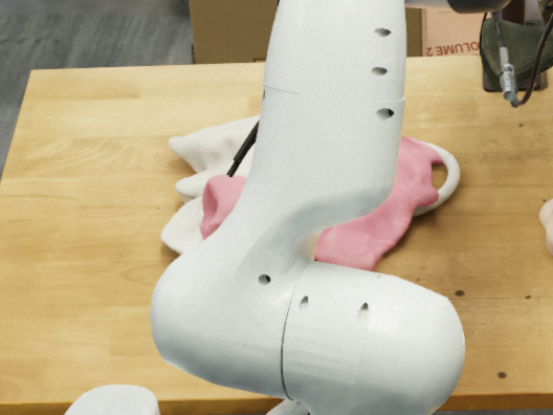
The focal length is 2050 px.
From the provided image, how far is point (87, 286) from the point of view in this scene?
2164 millimetres

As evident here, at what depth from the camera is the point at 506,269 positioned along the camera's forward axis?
6.993 feet

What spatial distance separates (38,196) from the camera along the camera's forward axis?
229.7 cm

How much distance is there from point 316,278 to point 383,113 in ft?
0.450

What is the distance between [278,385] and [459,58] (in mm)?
940

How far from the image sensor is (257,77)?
2.454 meters

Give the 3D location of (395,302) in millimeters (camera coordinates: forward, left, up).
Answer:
(1562, -91, -72)

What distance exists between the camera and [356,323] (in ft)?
5.102

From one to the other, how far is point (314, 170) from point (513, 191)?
725mm

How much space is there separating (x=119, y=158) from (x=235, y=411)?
43.5 cm

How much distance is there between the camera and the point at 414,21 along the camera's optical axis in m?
2.874

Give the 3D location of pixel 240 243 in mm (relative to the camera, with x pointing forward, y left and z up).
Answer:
(1581, 28, -28)

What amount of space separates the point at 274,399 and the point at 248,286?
44.4 cm

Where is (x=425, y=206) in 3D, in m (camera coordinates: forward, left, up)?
(2.210, -0.161, 0.001)

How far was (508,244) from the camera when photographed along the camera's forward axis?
2.164 meters

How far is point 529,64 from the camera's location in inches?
84.36

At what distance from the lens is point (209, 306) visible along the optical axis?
1.592 meters
